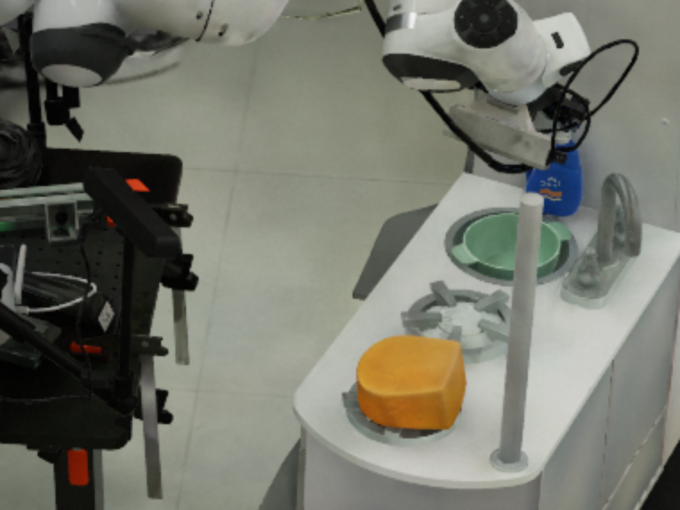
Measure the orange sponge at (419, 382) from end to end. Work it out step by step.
Real size ~ 13.0 cm
Edge pixels: (356, 382), (466, 382)
Size in pixels = 466 - 356 = 110 px
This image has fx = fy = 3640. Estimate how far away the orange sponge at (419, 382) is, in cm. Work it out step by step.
Distance from the camera = focal length * real size / size in pixels = 3640 * 13.0 / 110 = 430.2 cm
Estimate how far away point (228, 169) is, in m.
6.11
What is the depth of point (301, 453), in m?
4.23
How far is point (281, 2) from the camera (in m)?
4.11
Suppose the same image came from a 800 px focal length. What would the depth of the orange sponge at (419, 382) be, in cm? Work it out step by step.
Distance from the camera = focal length * real size / size in pixels = 800 * 13.0 / 110 = 94.5 cm
